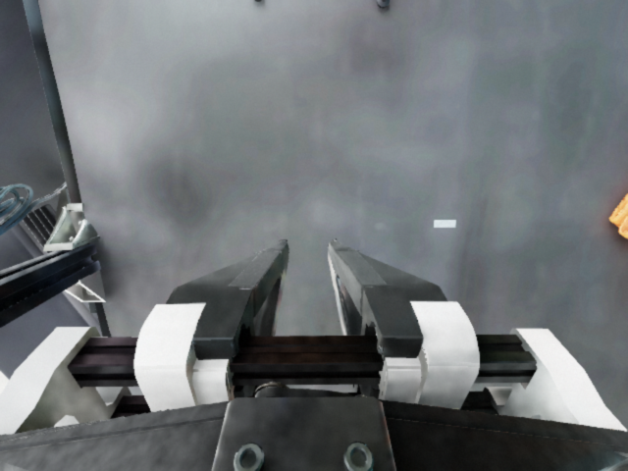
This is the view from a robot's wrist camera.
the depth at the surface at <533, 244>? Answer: 23.2cm.
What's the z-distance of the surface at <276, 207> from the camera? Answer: 21.9cm.
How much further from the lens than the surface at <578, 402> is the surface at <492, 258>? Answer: 16.2cm.
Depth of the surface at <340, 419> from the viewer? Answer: 4.8cm.
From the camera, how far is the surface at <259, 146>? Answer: 20.7cm.
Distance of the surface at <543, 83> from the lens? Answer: 20.1cm.
